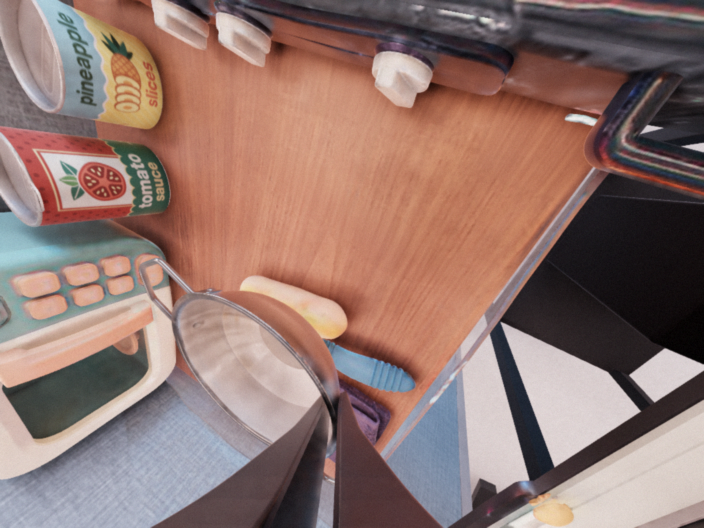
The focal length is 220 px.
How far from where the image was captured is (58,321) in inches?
7.38

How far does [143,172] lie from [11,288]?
4.71 inches

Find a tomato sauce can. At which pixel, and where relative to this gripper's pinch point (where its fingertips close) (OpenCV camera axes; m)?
(105, 169), offset (-0.182, -0.136, 0.067)

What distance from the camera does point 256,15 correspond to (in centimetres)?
10.5

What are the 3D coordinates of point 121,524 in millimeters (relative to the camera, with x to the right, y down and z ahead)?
(-246, 278, 238)

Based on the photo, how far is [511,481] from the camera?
103.5cm

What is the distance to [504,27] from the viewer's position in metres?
0.07

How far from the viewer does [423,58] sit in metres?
0.09

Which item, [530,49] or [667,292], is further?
[667,292]

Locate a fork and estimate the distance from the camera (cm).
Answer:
[352,360], 17.3 cm

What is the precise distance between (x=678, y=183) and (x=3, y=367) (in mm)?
379

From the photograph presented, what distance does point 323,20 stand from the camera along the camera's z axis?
92mm

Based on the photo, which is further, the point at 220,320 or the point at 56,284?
the point at 56,284

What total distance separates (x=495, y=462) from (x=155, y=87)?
1.59 meters

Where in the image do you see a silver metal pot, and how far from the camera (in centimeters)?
(232,345), 13.8 centimeters

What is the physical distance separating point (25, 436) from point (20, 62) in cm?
30.7

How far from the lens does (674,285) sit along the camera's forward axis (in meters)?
0.28

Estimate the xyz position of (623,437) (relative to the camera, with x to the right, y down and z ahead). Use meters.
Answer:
(0.171, 0.110, 0.141)

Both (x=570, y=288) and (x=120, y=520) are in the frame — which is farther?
(x=570, y=288)

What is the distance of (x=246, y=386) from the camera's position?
14.0 cm
